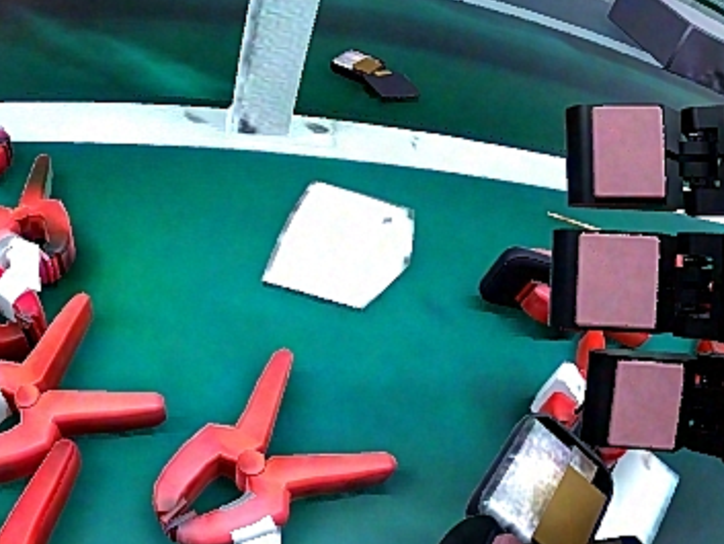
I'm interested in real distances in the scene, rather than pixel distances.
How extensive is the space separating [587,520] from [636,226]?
0.971ft

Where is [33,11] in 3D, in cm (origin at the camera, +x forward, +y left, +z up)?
(39.5, 29.5, 23.3)

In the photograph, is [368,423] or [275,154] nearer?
[368,423]

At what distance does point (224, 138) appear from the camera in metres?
0.315

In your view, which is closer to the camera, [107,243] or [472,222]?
[107,243]

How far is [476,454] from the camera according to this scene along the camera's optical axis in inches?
8.20

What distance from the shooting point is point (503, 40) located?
0.565 m

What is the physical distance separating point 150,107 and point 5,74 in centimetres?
12.6

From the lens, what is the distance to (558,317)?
13.6cm

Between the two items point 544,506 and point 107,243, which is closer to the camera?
point 544,506

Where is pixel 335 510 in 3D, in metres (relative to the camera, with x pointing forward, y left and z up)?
(0.181, 0.011, -0.083)

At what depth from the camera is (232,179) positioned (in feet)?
0.954

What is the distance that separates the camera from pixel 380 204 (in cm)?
30.1

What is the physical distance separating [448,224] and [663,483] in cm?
17.8

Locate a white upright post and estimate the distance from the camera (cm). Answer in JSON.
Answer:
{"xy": [263, 54], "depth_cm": 28.1}

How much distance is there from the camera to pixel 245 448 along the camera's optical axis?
0.568 ft

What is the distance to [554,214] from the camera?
337mm

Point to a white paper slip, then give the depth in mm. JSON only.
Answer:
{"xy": [329, 222], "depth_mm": 280}

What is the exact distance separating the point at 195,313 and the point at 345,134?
16.9 centimetres
